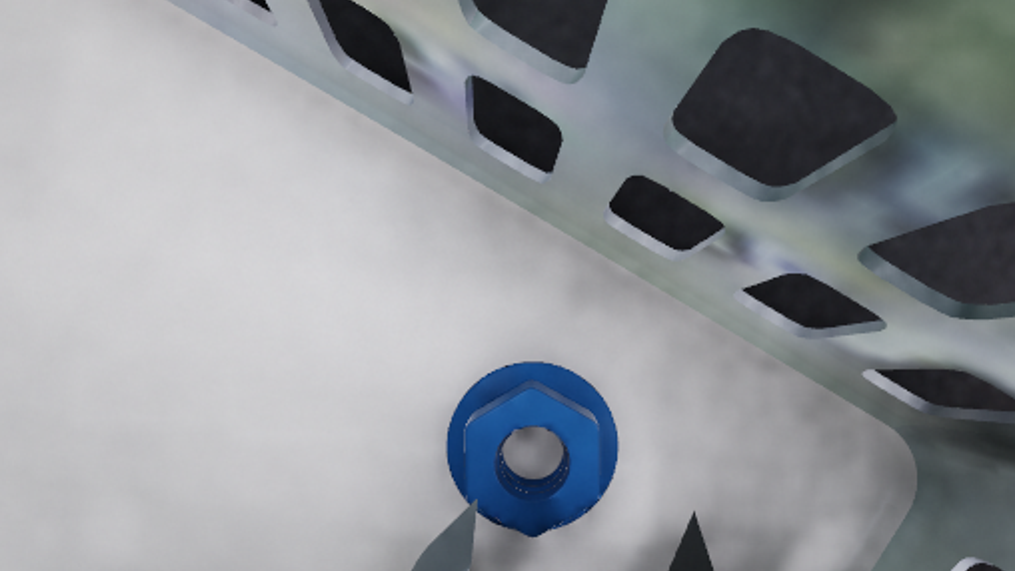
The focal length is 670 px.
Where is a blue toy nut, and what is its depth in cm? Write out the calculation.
Location: (530, 396)
Edges: (471, 385), (593, 507)
Apparent size = √((593 − 471)² + (507 − 385)²) = 173 px
True size ≈ 3.2 cm
Depth = focal length × true size ÷ apparent size = 670 × 3.2 ÷ 173 = 12.4 cm
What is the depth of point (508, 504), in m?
0.116
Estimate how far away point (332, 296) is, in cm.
12.8
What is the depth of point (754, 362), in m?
0.128
